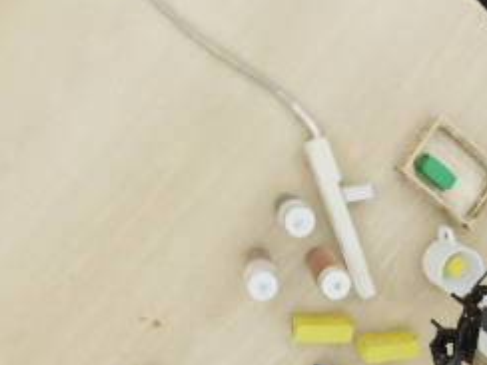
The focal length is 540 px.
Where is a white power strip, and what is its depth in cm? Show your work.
Pixel: (326, 166)
Edges: (314, 139), (370, 297)
Span in pixels = √((370 - 314)² + (297 - 139)²) = 168 px
Real span ≈ 26.4 cm
Distance from the camera = focal length × real span / span in pixels = 540 × 26.4 / 168 = 84.9 cm
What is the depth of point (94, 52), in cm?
84.4
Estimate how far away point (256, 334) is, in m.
0.893
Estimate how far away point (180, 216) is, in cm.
87.2
